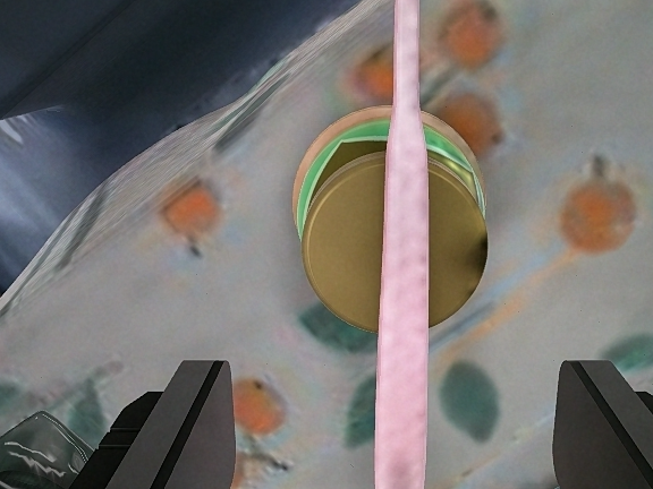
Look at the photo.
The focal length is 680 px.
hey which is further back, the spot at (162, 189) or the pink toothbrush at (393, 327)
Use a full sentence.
Between the spot at (162, 189) and the pink toothbrush at (393, 327), the more distant from the lens is the spot at (162, 189).
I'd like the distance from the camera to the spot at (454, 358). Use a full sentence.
The camera depth at the spot at (454, 358) is 23.7 cm.
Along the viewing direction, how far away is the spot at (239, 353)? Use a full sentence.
The spot at (239, 353) is at a depth of 24.1 cm.
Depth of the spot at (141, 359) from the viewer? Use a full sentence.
The camera depth at the spot at (141, 359) is 24.4 cm.
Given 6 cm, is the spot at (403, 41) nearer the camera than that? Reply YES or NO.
NO.
